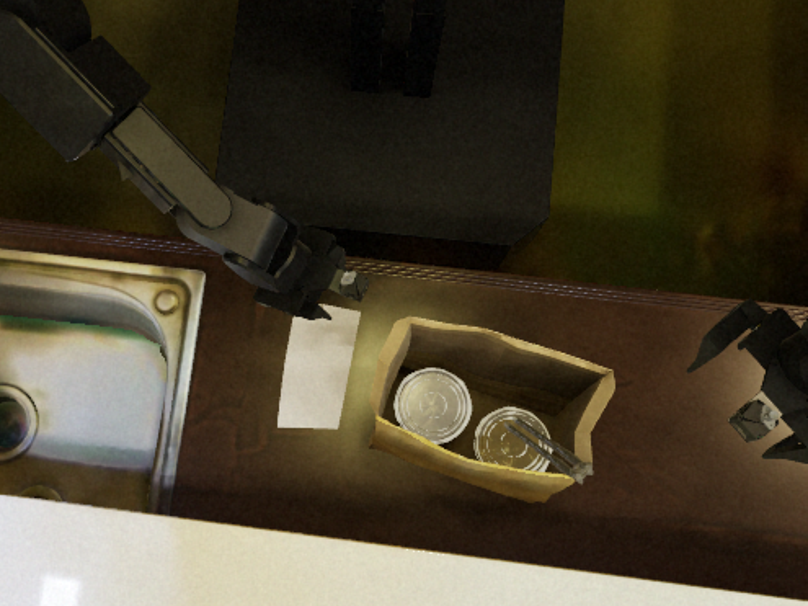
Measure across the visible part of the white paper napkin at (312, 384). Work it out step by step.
Real span ≈ 15.8 cm
Endpoints: (304, 427), (328, 305)
Span in pixels = √((328 − 304)² + (427 − 305)²) = 124 px
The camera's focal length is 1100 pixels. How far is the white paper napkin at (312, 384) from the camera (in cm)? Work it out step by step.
Distance = focal length × real span ÷ span in pixels = 1100 × 15.8 ÷ 124 = 140.2 cm
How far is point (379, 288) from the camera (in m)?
1.411
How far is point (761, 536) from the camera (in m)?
1.320
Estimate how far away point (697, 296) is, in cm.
138.4
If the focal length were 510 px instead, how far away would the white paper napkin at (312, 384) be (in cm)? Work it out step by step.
Distance = focal length × real span ÷ span in pixels = 510 × 15.8 ÷ 124 = 65.0 cm
